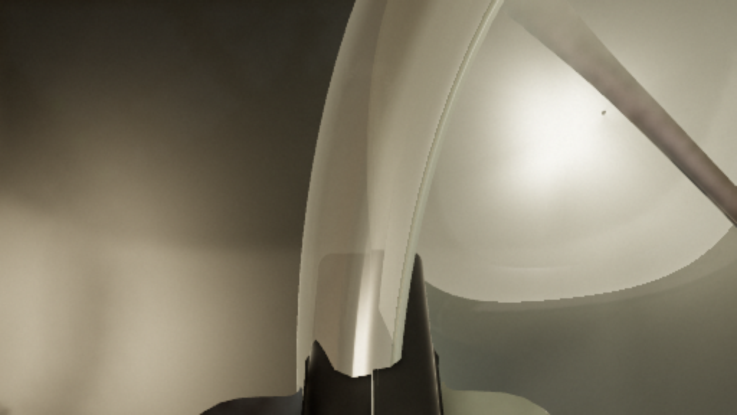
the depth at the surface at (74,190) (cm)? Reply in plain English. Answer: The camera sees the surface at (74,190) at a depth of 19.0 centimeters.
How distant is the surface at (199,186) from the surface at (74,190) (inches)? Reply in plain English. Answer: The direct distance between the surface at (74,190) and the surface at (199,186) works out to 1.1 inches.
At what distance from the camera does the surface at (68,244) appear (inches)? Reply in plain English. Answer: The surface at (68,244) lies at roughly 7.7 inches from the camera.
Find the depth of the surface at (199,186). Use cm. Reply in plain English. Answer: From the lens, the surface at (199,186) is about 19.6 centimeters away.
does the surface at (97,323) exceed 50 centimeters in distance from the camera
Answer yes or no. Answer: No.
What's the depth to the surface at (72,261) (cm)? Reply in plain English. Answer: The z-distance from the camera to the surface at (72,261) is 19.7 centimeters.
